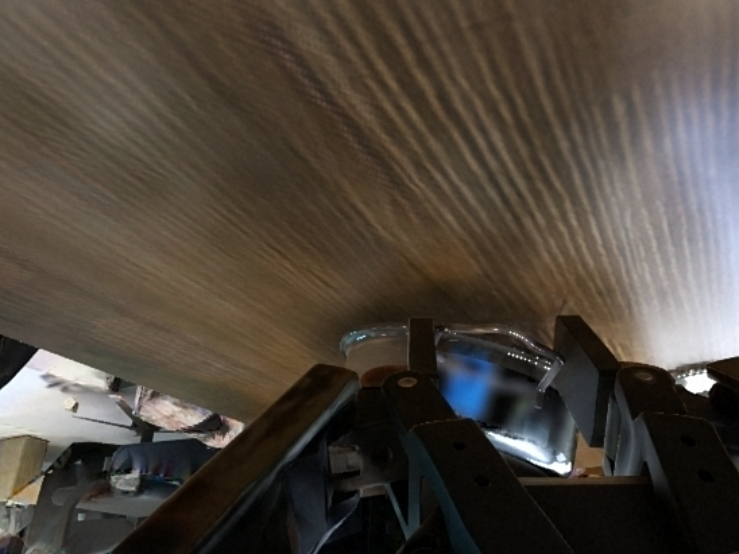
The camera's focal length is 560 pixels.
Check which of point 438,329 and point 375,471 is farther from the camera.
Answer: Point 438,329
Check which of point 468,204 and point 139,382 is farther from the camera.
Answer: Point 139,382
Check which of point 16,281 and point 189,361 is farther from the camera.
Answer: Point 189,361
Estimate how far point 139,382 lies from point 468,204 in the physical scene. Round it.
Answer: About 0.18 m
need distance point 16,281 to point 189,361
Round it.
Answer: About 0.08 m
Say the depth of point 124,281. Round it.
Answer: About 0.18 m
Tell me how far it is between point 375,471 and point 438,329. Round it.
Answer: About 0.05 m
